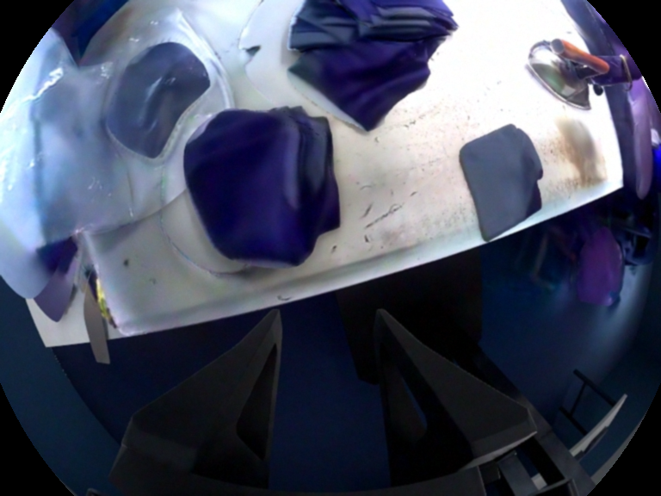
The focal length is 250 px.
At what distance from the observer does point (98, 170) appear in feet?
0.811

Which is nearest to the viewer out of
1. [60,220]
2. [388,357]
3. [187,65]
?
[388,357]

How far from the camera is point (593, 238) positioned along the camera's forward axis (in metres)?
0.770

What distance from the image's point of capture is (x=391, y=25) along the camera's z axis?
23.6 centimetres

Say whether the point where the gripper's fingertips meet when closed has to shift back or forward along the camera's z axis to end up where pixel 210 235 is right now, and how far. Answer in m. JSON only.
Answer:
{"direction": "forward", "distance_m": 0.199}

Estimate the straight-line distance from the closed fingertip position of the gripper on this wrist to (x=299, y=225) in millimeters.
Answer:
198

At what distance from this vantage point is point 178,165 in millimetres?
305

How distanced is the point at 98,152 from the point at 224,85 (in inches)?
9.53

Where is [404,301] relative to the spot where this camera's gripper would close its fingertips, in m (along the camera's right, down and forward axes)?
(0.282, 0.173, 0.788)

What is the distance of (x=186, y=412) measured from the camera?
37 millimetres

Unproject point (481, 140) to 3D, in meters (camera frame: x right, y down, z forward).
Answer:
(0.241, -0.171, 0.315)

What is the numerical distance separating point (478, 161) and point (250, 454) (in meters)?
0.421

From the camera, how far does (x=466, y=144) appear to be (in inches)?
12.47

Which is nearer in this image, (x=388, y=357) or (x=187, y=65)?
(x=388, y=357)

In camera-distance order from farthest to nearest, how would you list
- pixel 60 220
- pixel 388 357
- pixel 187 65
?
pixel 187 65 → pixel 60 220 → pixel 388 357

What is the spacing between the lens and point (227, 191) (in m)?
0.282

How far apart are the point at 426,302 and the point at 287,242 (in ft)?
2.532

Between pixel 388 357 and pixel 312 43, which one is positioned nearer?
pixel 388 357

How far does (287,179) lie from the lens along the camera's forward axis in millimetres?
281

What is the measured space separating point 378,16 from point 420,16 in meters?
0.072

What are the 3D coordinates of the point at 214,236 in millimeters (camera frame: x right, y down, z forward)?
(-155, -16, 305)

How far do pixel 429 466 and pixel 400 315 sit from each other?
923 mm

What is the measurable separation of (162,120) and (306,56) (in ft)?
0.760

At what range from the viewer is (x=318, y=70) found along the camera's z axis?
11.00 inches

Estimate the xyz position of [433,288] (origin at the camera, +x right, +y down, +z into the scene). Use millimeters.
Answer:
(399, 158, 888)

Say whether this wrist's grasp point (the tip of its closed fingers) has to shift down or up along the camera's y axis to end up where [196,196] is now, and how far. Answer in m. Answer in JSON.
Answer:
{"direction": "up", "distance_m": 0.101}
